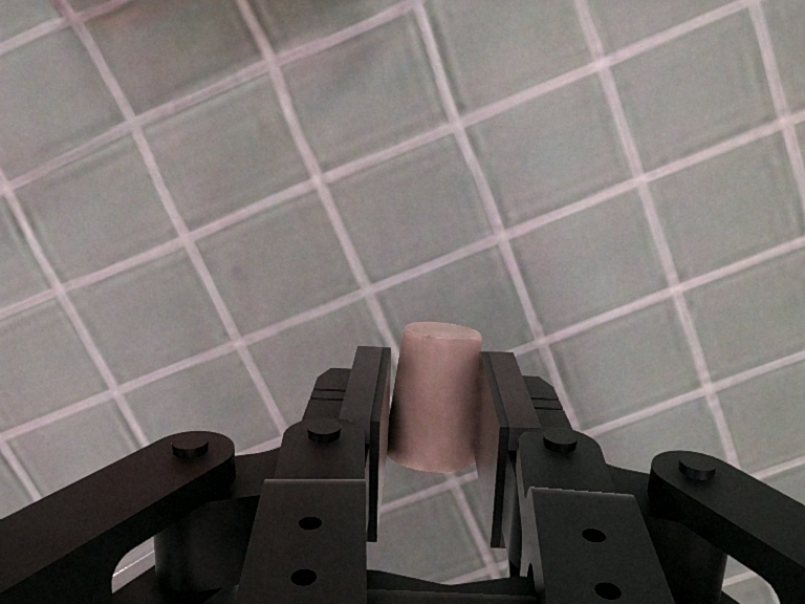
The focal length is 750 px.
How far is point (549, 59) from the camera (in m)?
0.229
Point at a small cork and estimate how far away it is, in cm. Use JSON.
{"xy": [422, 430], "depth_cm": 14.7}
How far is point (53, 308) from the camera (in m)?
0.253
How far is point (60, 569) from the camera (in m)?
0.082
